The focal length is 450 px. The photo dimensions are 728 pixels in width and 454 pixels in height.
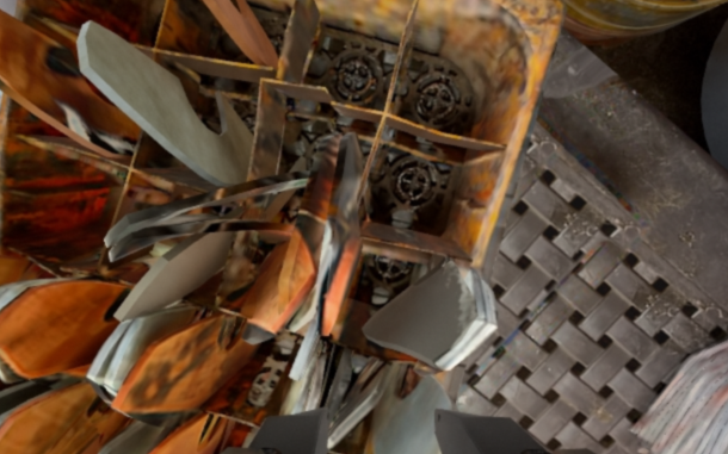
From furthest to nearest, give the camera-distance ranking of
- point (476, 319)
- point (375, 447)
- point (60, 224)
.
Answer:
point (60, 224), point (375, 447), point (476, 319)

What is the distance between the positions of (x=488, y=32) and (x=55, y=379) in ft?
1.043

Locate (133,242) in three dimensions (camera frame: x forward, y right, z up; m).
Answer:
(0.191, -0.097, -0.007)

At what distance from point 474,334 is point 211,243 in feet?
0.484

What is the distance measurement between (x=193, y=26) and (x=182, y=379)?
0.214 meters

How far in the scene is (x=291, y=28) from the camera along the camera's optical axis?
25.6cm

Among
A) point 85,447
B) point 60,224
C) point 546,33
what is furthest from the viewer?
point 60,224

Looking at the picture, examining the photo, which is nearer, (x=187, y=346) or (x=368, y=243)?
(x=187, y=346)

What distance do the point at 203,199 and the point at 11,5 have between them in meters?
0.183

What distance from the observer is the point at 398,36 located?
0.338m

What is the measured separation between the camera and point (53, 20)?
0.255 meters

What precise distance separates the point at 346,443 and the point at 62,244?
0.232 meters

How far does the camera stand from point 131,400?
20.3 centimetres

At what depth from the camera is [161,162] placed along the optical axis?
295mm

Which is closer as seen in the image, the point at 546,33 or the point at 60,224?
the point at 546,33

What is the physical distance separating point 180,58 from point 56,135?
10.4 centimetres

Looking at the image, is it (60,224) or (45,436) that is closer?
(45,436)

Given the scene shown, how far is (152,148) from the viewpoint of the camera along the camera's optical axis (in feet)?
0.908

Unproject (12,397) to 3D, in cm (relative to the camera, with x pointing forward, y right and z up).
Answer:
(23.8, -18.5, -9.0)

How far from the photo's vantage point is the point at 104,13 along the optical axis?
1.002ft

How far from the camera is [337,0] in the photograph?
301 millimetres

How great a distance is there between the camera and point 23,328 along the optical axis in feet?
0.699

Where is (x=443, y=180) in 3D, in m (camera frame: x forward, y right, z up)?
(0.368, 0.064, 0.037)
